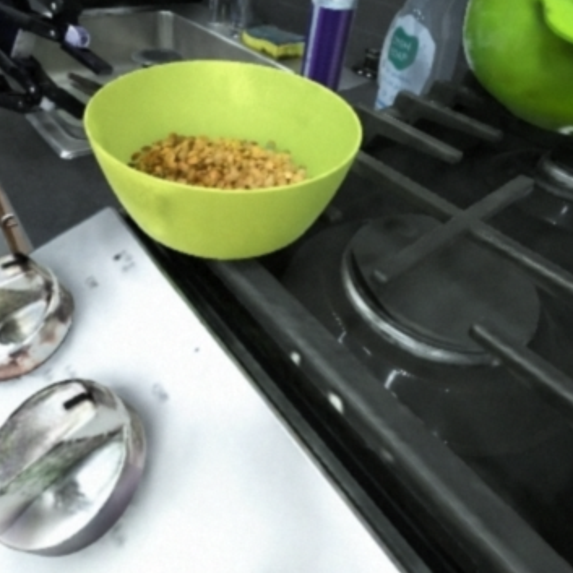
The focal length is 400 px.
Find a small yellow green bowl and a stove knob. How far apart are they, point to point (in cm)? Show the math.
Small yellow green bowl: pixel (221, 85), depth: about 22.7 cm
Stove knob: pixel (80, 469), depth: about 12.6 cm
Offset across the image: about 16.0 cm
Depth offset = 22.7 - 12.6 = 10.1 cm
Total distance = sqrt(offset across the image^2 + depth offset^2) = sqrt(16.0^2 + 10.1^2) = 18.9 cm
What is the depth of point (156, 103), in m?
0.217
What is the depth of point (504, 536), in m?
0.107
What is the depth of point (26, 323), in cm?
16.5
